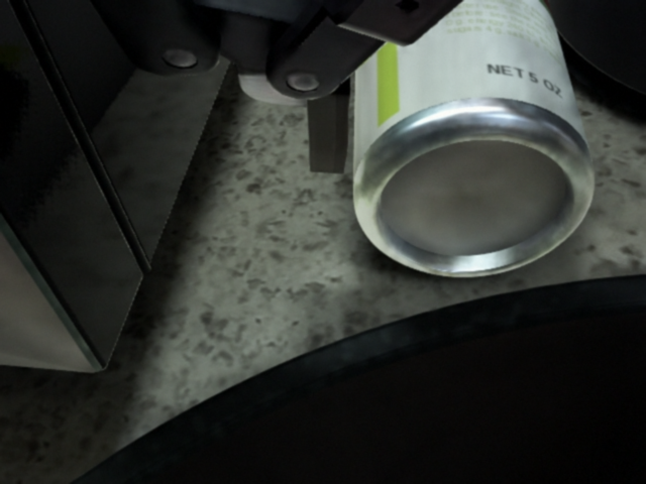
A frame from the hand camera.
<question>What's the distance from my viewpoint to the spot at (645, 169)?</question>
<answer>20.5 cm.</answer>
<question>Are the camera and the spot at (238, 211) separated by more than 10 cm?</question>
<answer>Yes.</answer>
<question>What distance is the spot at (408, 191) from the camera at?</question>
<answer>17.0 cm.</answer>
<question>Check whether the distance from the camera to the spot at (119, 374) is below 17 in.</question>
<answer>Yes.</answer>
